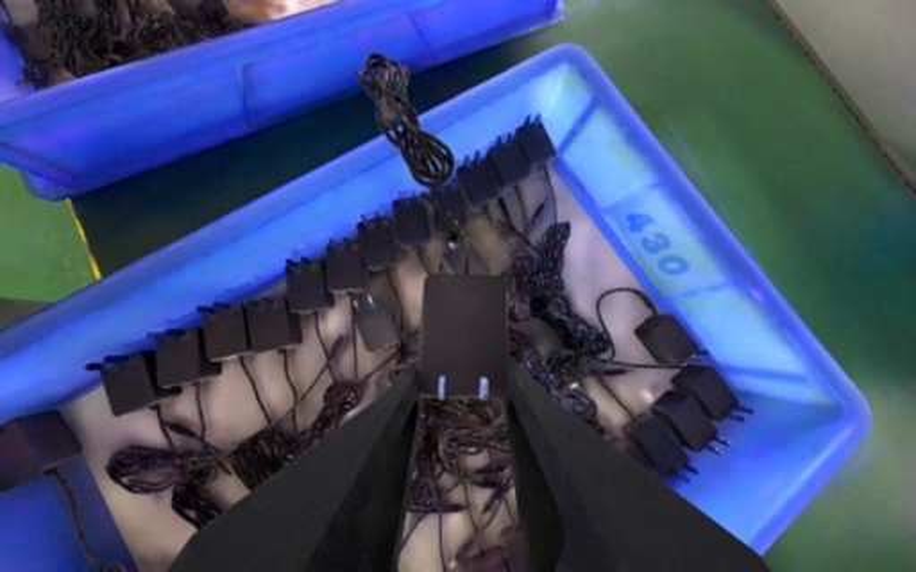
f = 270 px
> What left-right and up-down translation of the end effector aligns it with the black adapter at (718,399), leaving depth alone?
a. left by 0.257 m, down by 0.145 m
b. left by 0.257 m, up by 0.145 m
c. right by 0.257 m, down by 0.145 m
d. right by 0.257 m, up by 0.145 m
c.
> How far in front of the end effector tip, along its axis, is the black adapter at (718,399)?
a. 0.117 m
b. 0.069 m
a.
